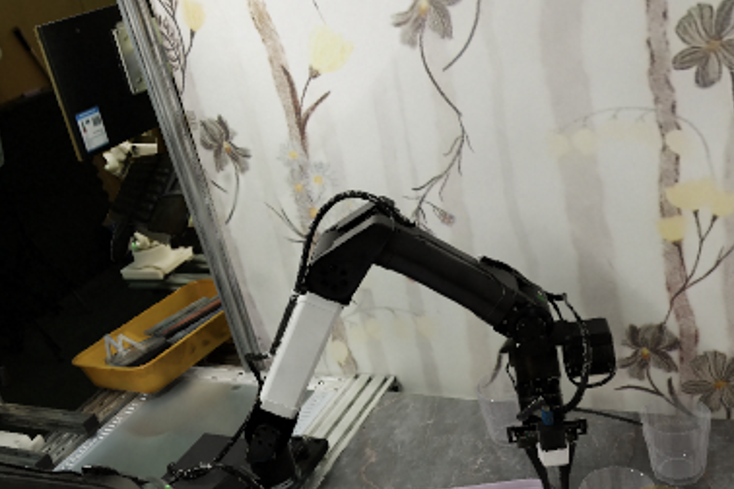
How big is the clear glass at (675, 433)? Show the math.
Physical span: about 11.4 cm
Endpoints: (675, 396), (675, 485)
Apparent span = 485 - 396 = 89 px
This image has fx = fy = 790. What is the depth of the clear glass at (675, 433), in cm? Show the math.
Distance = focal length * physical span / apparent span = 790 * 11.4 / 89 = 101.2 cm
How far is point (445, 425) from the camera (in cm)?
124.5
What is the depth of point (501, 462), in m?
1.14
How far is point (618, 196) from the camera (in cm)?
107.7
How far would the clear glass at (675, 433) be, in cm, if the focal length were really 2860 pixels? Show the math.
Distance = focal length * physical span / apparent span = 2860 * 11.4 / 89 = 366.3 cm
